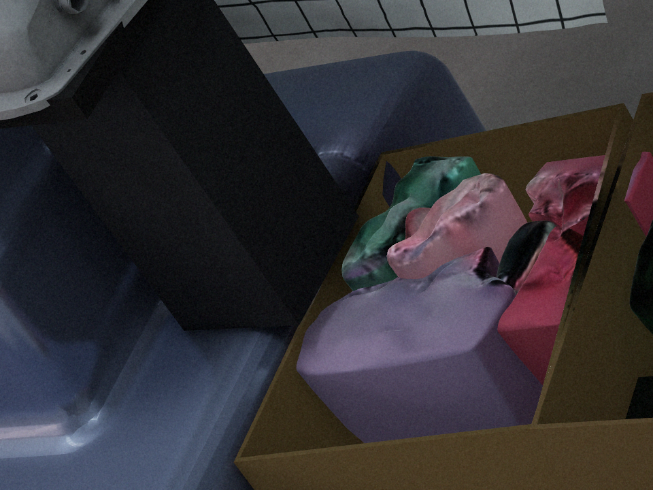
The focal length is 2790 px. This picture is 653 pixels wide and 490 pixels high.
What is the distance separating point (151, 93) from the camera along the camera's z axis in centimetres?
241.3

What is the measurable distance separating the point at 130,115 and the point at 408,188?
348 millimetres

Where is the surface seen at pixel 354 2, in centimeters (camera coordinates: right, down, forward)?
(2.6, -22.3, 256.4)

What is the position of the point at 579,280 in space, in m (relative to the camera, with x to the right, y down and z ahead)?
(0.222, 0.031, 2.442)

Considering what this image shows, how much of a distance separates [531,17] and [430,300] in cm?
28.2

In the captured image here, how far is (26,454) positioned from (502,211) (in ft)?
1.645

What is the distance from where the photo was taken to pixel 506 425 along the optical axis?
8.350 feet

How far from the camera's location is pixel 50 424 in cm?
261.2

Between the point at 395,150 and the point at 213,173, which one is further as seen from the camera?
the point at 395,150

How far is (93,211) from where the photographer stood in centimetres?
263.9

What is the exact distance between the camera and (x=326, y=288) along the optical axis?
2.638 meters

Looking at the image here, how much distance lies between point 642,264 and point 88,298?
528mm

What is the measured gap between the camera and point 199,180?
245.7 centimetres

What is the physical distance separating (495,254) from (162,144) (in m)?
0.354

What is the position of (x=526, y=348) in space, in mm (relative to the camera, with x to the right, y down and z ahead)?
(179, 93, 2495)

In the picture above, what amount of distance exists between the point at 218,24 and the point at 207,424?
1.184ft

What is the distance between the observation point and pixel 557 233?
2.539 meters

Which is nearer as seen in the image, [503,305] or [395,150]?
[503,305]

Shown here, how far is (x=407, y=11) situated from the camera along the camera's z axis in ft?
8.314

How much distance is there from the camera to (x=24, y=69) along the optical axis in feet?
7.668
